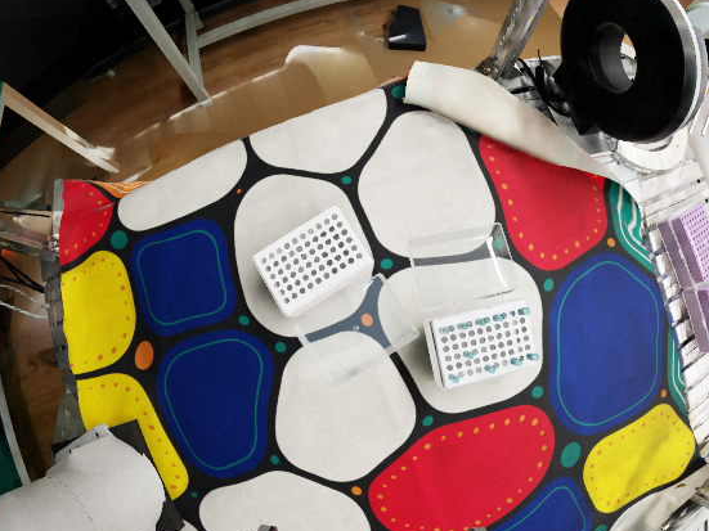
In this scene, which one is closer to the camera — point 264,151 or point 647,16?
point 647,16

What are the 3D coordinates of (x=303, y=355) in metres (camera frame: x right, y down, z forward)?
(-0.065, 0.112, 0.453)

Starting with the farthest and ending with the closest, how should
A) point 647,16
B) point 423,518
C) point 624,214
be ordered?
point 624,214
point 423,518
point 647,16

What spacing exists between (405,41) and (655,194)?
3.885 feet

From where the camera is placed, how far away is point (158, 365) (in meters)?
0.461

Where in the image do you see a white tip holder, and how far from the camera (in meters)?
(350, 325), 0.444 meters

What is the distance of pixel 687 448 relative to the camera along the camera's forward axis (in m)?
0.389

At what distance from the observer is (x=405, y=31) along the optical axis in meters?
1.310

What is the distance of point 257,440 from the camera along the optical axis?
43.8 cm

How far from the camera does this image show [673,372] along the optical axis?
0.415 m

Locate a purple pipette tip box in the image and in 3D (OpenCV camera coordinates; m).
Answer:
[678,234], at (0.489, -0.054, 0.408)

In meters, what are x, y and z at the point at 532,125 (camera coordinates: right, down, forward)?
(0.246, -0.201, 0.455)

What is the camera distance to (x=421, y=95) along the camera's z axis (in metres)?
0.478

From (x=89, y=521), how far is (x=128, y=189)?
1.652ft

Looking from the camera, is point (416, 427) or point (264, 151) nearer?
point (416, 427)

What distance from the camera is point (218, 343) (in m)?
0.461

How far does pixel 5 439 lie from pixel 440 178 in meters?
0.995

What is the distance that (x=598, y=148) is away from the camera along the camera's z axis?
472 mm

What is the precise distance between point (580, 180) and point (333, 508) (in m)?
0.585
